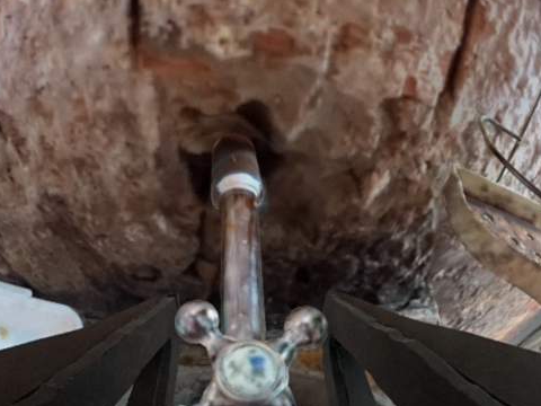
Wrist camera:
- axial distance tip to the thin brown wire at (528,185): 0.046 m
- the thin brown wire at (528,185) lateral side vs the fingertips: Right
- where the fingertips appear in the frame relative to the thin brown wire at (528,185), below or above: Below
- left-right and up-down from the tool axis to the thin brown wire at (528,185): Right 0.157 m; up 0.031 m
